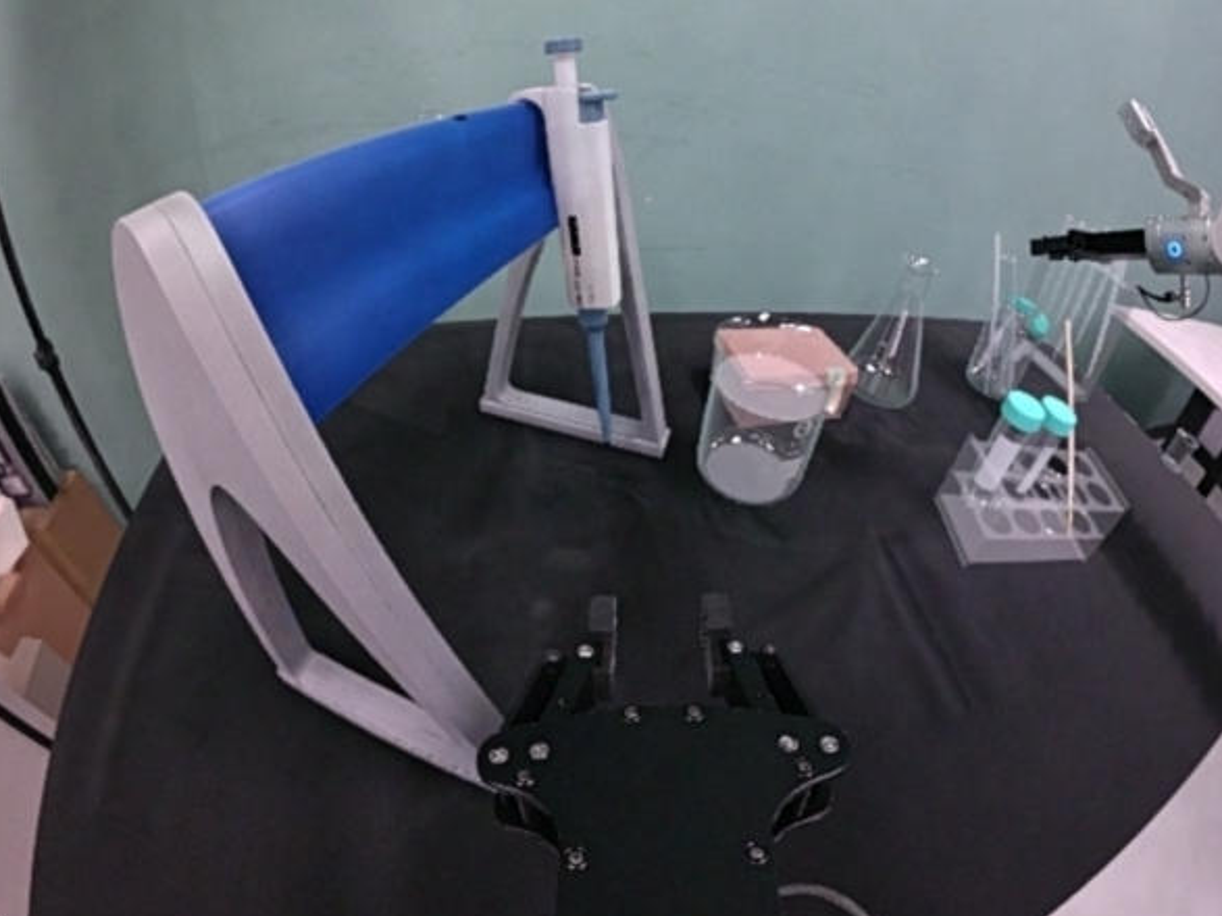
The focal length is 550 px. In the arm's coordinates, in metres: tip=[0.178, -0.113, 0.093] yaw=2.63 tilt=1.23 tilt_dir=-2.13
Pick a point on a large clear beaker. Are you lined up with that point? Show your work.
Large clear beaker: at (794, 392)
Spot straight below the gripper: (630, 739)
Offset right in the picture: about 0.095 m
Offset up in the picture: about 0.172 m
Picture right, in the arm's axes = (cos(yaw), sin(yaw)) = (cos(2.63), sin(2.63)) = (-0.872, 0.490)
Picture up, in the arm's axes = (-sin(yaw), cos(yaw)) = (-0.490, -0.872)
Move = offset right * picture right + offset up * picture up = 0.095 * (-0.872, 0.490) + 0.172 * (-0.490, -0.872) = (-0.167, -0.103) m
Target = tip + move = (0.178, -0.113) + (-0.167, -0.103) = (0.011, -0.216) m
Distance to move = sqrt((-0.167)^2 + (-0.103)^2) = 0.196 m
Lined up (within 0.02 m)? 0.196 >= 0.02, so no
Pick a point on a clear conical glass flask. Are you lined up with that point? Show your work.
Clear conical glass flask: at (900, 359)
Spot straight below the gripper: (630, 739)
Offset right in the picture: about 0.259 m
Offset up in the picture: about 0.320 m
Picture right, in the arm's axes = (cos(yaw), sin(yaw)) = (cos(2.63), sin(2.63)) = (-0.872, 0.490)
Picture up, in the arm's axes = (-sin(yaw), cos(yaw)) = (-0.490, -0.872)
Move = offset right * picture right + offset up * picture up = 0.259 * (-0.872, 0.490) + 0.320 * (-0.490, -0.872) = (-0.383, -0.152) m
Target = tip + move = (0.178, -0.113) + (-0.383, -0.152) = (-0.205, -0.265) m
Distance to move = sqrt((-0.383)^2 + (-0.152)^2) = 0.412 m
Lined up (within 0.02 m)? 0.412 >= 0.02, so no
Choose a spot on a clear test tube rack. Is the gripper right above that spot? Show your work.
Clear test tube rack: at (1033, 521)
Spot straight below the gripper: (630, 739)
Offset right in the picture: about 0.360 m
Offset up in the picture: about 0.154 m
Picture right, in the arm's axes = (cos(yaw), sin(yaw)) = (cos(2.63), sin(2.63)) = (-0.872, 0.490)
Picture up, in the arm's axes = (-sin(yaw), cos(yaw)) = (-0.490, -0.872)
Move = offset right * picture right + offset up * picture up = 0.360 * (-0.872, 0.490) + 0.154 * (-0.490, -0.872) = (-0.389, 0.042) m
Target = tip + move = (0.178, -0.113) + (-0.389, 0.042) = (-0.211, -0.071) m
Distance to move = sqrt((-0.389)^2 + 0.042^2) = 0.391 m
Lined up (within 0.02 m)? 0.391 >= 0.02, so no
